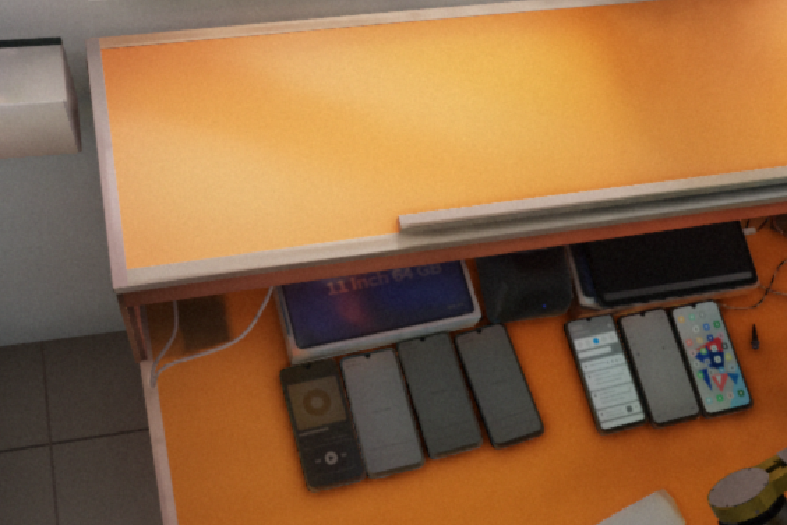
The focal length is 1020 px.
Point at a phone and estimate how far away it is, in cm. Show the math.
Position in the image: (376, 426)
Edge pixels: (367, 352), (397, 473)
Size in pixels = √((397 − 367)² + (473 − 352)²) = 125 px
Actual size ≈ 17.0 cm
Depth = focal length × actual size / size in pixels = 1020 × 17.0 / 125 = 138.7 cm
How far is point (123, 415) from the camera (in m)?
2.184
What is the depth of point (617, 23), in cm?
129.9
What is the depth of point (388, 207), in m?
1.163
